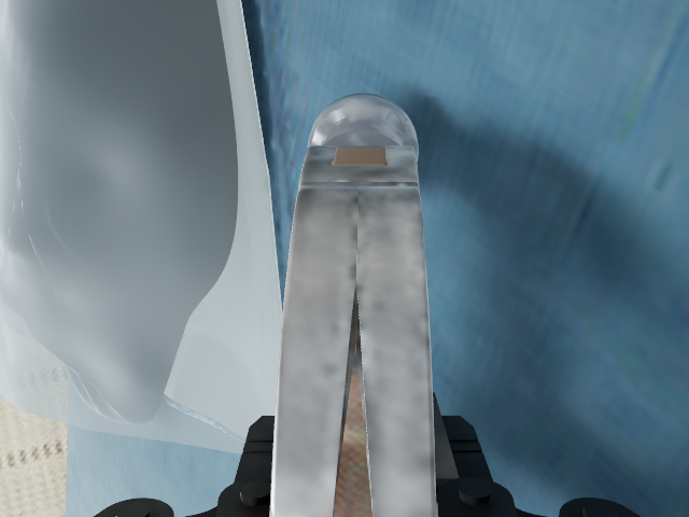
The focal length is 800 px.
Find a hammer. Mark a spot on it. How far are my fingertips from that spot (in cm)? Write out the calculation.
Where the fingertips would meet: pixel (360, 449), depth ≈ 16.6 cm
Hammer: pixel (365, 462), depth ≈ 14.8 cm
Forward = object depth - fingertip depth = 14.8 - 16.6 = -1.8 cm
Right of the fingertips ≈ 0.1 cm
Down from the fingertips ≈ -0.2 cm
Distance = sqrt(forward^2 + right^2 + down^2) = sqrt((-1.8)^2 + 0.1^2 + (-0.2)^2) = 1.8 cm
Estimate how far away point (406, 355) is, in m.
0.111
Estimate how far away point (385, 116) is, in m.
0.169
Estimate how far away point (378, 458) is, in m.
0.107
